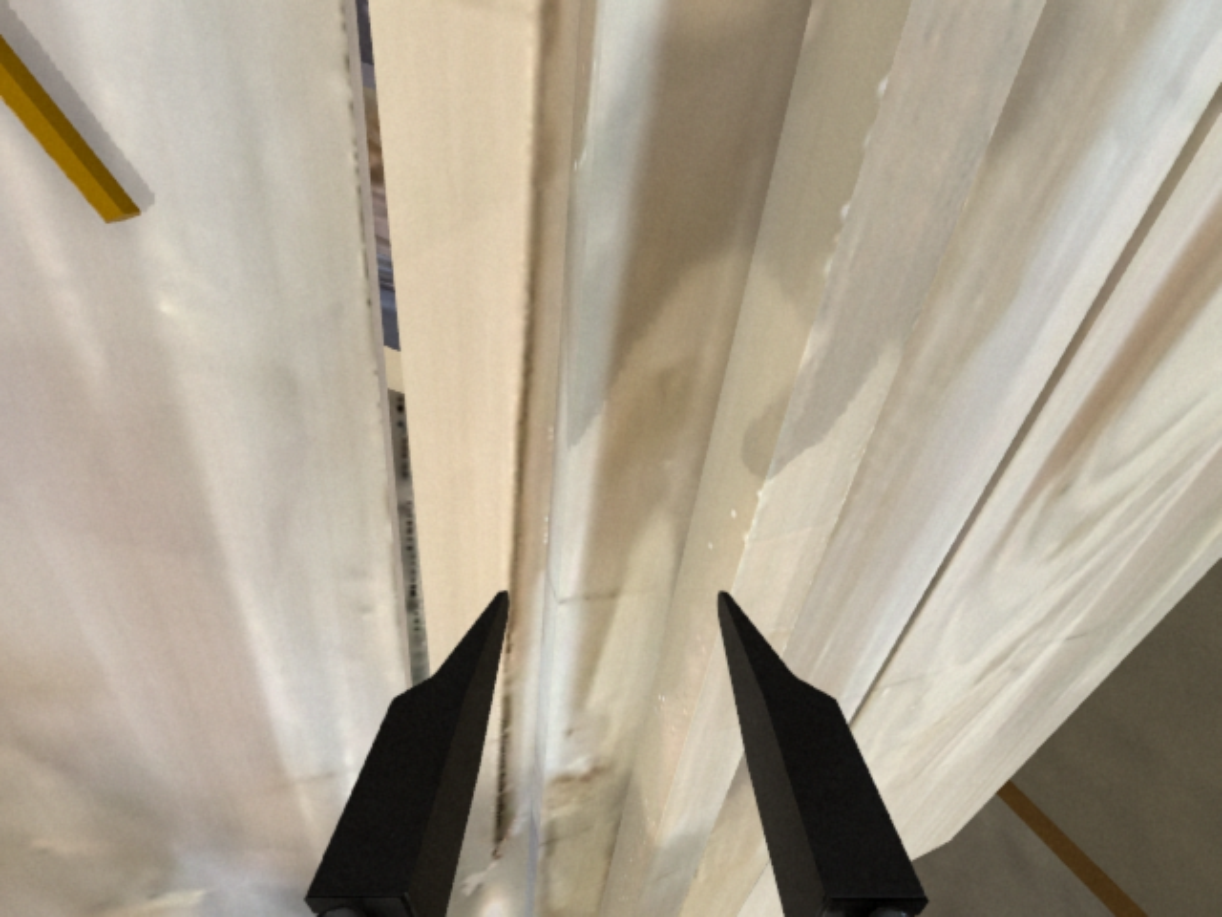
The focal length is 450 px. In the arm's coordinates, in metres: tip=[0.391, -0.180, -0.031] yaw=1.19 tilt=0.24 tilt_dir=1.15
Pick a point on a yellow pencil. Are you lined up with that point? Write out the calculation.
Yellow pencil: at (62, 144)
Where the gripper would land: (584, 511)
Gap right in the picture: about -0.098 m
Gap up in the picture: about 0.097 m
Picture right, in the arm's axes = (cos(yaw), sin(yaw)) = (cos(1.19), sin(1.19)) = (0.372, 0.928)
Picture up, in the arm's axes = (-sin(yaw), cos(yaw)) = (-0.928, 0.372)
Move = gap right * picture right + gap up * picture up = -0.098 * (0.372, 0.928) + 0.097 * (-0.928, 0.372) = (-0.126, -0.055) m
Goal = tip + move = (0.391, -0.180) + (-0.126, -0.055) = (0.265, -0.235) m
Distance to move = sqrt((-0.126)^2 + (-0.055)^2) = 0.137 m
Lined up (within 0.02 m)? 0.137 >= 0.02, so no
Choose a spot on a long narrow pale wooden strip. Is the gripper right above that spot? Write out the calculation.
Long narrow pale wooden strip: at (860, 123)
Where the gripper would land: (584, 511)
Gap right in the picture: about 0.057 m
Gap up in the picture: about 0.103 m
Picture right, in the arm's axes = (cos(yaw), sin(yaw)) = (cos(1.19), sin(1.19)) = (0.372, 0.928)
Picture up, in the arm's axes = (-sin(yaw), cos(yaw)) = (-0.928, 0.372)
Move = gap right * picture right + gap up * picture up = 0.057 * (0.372, 0.928) + 0.103 * (-0.928, 0.372) = (-0.074, 0.091) m
Goal = tip + move = (0.391, -0.180) + (-0.074, 0.091) = (0.317, -0.089) m
Distance to move = sqrt((-0.074)^2 + 0.091^2) = 0.117 m
Lined up (within 0.02 m)? 0.117 >= 0.02, so no
